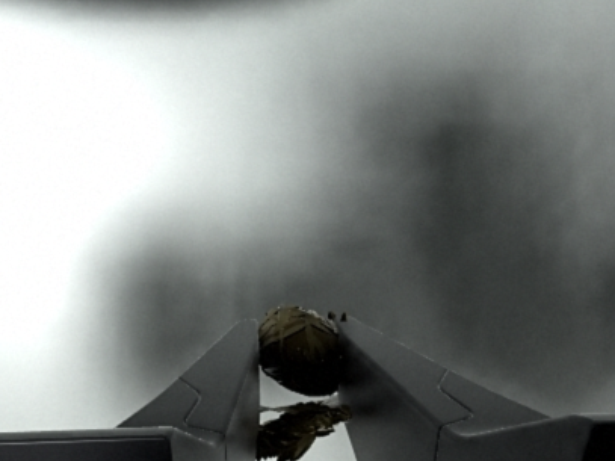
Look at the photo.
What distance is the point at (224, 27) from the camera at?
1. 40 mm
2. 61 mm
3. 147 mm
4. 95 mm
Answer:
3
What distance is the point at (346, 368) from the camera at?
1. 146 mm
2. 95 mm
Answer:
2
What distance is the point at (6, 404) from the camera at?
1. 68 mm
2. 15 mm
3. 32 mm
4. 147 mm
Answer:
4
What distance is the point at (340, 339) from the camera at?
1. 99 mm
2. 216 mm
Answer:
1
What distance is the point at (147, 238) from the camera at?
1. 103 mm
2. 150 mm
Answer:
2
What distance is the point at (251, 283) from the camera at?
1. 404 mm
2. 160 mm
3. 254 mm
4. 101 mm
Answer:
2
